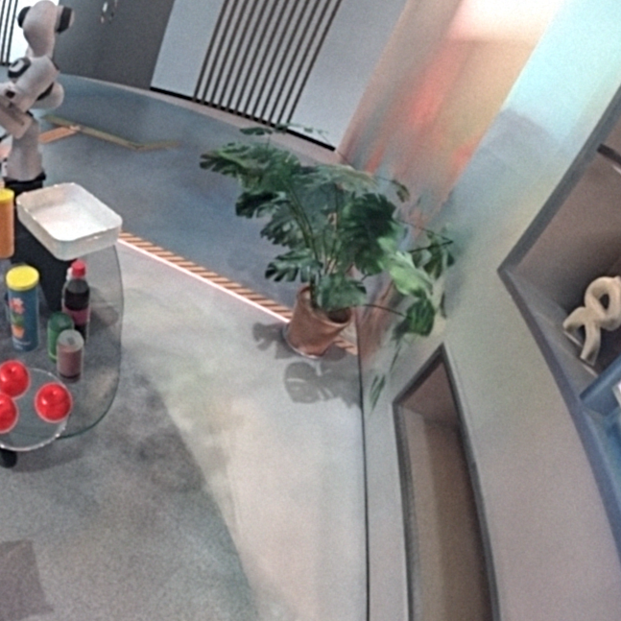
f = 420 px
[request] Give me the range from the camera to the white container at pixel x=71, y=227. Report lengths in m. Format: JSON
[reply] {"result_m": 1.22}
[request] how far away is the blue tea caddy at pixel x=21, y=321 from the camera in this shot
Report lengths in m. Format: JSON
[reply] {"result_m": 0.75}
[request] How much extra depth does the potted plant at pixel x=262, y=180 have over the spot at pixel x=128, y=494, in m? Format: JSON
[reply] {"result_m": 0.57}
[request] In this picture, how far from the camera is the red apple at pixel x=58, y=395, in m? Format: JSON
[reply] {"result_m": 0.69}
